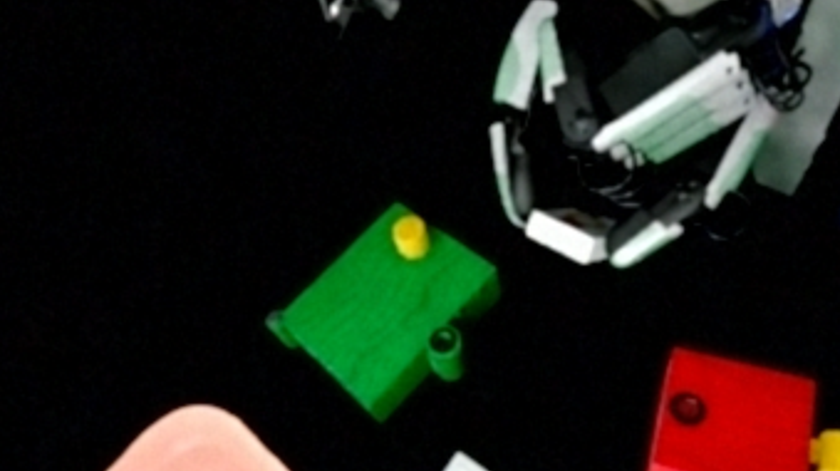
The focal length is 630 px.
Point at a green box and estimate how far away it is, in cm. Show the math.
Position in the image: (363, 333)
Endpoints: (333, 376), (464, 245)
Size in the image = sqrt((464 - 333)^2 + (376 - 245)^2) = 185 px
Physical size ≈ 11.0 cm
Distance = focal length * physical size / size in the image = 630 * 11.0 / 185 = 37.5 cm
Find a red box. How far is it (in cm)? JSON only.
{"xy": [722, 425], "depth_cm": 27.3}
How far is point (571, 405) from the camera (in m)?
0.347
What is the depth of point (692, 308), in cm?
35.7
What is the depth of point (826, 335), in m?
0.331
